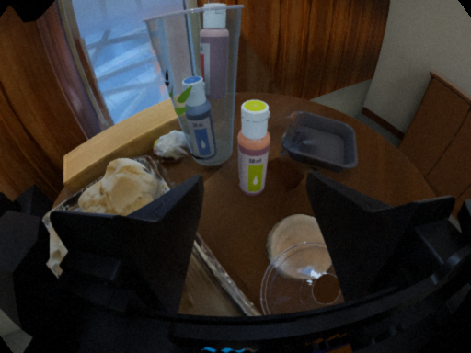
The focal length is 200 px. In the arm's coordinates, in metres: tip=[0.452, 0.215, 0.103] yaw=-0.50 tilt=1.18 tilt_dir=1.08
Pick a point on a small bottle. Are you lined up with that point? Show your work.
Small bottle: pixel (255, 152)
Going straight down, the gripper lands at: (251, 241)
Offset right in the picture: about 0.004 m
Offset up in the picture: about 0.053 m
Picture right, in the arm's axes = (cos(yaw), sin(yaw)) = (cos(-0.50), sin(-0.50)) = (0.878, -0.479)
Picture up, in the arm's axes = (-sin(yaw), cos(yaw)) = (0.479, 0.878)
Move = offset right * picture right + offset up * picture up = 0.004 * (0.878, -0.479) + 0.053 * (0.479, 0.878) = (0.029, 0.045) m
Target = tip + move = (0.452, 0.215) + (0.029, 0.045) = (0.481, 0.260) m
Length of the move = sqrt(0.029^2 + 0.045^2) = 0.054 m
Lined up (within 0.02 m)? 0.054 >= 0.02, so no
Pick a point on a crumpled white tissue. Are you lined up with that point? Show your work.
Crumpled white tissue: pixel (163, 146)
Going straight down, the gripper lands at: (251, 241)
Offset right in the picture: about -0.107 m
Offset up in the picture: about 0.114 m
Picture right, in the arm's axes = (cos(yaw), sin(yaw)) = (cos(-0.50), sin(-0.50)) = (0.878, -0.479)
Picture up, in the arm's axes = (-sin(yaw), cos(yaw)) = (0.479, 0.878)
Move = offset right * picture right + offset up * picture up = -0.107 * (0.878, -0.479) + 0.114 * (0.479, 0.878) = (-0.039, 0.151) m
Target = tip + move = (0.452, 0.215) + (-0.039, 0.151) = (0.413, 0.366) m
Length of the move = sqrt((-0.039)^2 + 0.151^2) = 0.156 m
Lined up (within 0.02 m)? 0.156 >= 0.02, so no
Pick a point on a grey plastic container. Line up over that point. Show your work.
Grey plastic container: pixel (339, 143)
Going straight down, the gripper lands at: (251, 241)
Offset right in the picture: about 0.146 m
Offset up in the picture: about 0.139 m
Picture right, in the arm's axes = (cos(yaw), sin(yaw)) = (cos(-0.50), sin(-0.50)) = (0.878, -0.479)
Picture up, in the arm's axes = (-sin(yaw), cos(yaw)) = (0.479, 0.878)
Move = offset right * picture right + offset up * picture up = 0.146 * (0.878, -0.479) + 0.139 * (0.479, 0.878) = (0.195, 0.052) m
Target = tip + move = (0.452, 0.215) + (0.195, 0.052) = (0.647, 0.267) m
Length of the move = sqrt(0.195^2 + 0.052^2) = 0.202 m
Lined up already (within 0.02 m)? 0.202 >= 0.02, so no
